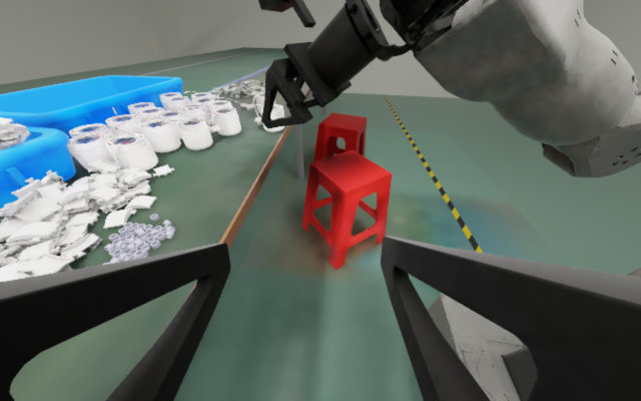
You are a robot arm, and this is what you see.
Seen from the camera, the surface at x=534, y=119 lies at a depth of 0.247 m.
When the standing housing at x=223, y=118 and the red stool at x=341, y=182 are compared by camera distance, the farther is the red stool.
The distance separating the white cylinder housing at x=132, y=146 and the surface at x=358, y=51 is roughly 0.372 m.
